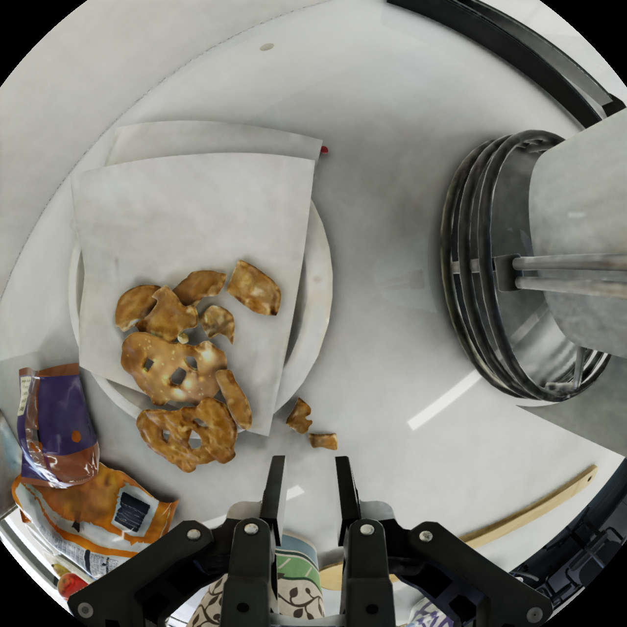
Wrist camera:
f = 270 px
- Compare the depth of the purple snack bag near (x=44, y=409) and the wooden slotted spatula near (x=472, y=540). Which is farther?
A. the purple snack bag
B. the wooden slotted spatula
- B
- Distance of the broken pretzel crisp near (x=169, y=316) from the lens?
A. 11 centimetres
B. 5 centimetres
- A
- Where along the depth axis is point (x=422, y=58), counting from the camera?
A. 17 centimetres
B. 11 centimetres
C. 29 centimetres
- B
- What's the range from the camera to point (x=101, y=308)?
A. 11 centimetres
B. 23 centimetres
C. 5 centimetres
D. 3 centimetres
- A
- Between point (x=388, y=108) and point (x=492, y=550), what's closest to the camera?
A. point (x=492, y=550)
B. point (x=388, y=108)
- B
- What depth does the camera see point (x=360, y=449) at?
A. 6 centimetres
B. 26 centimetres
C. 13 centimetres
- C
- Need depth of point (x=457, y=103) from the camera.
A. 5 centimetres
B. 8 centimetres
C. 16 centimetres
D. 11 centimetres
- D
